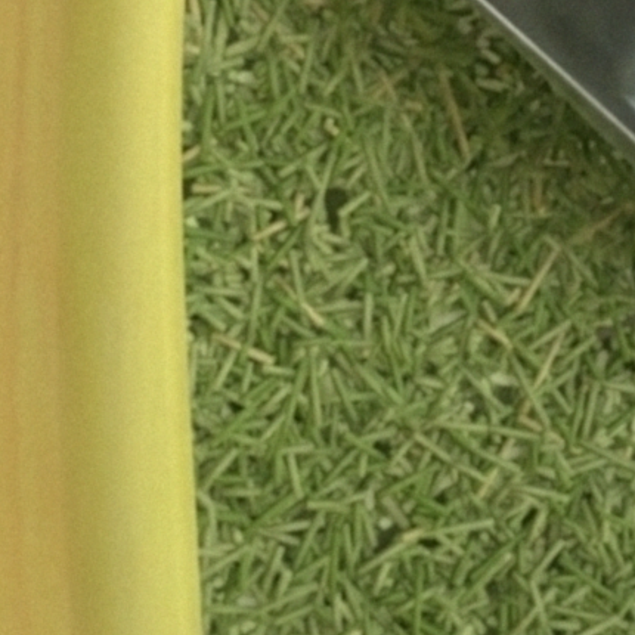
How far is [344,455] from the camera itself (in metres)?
0.238

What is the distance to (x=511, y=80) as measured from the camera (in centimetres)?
24.1

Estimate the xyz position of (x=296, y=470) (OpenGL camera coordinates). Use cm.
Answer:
(-0.4, -2.6, -23.4)

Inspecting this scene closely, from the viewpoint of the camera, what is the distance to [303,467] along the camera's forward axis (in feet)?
0.775

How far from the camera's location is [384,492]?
0.239 metres

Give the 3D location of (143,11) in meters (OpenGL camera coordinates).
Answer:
(-0.012, 0.021, -0.090)

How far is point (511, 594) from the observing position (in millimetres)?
248

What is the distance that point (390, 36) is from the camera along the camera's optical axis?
246 mm

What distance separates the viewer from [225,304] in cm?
22.8

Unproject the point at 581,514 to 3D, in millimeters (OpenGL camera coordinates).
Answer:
(50, -37, -251)

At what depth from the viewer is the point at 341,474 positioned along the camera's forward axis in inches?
9.38

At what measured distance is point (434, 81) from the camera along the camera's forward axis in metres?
0.233
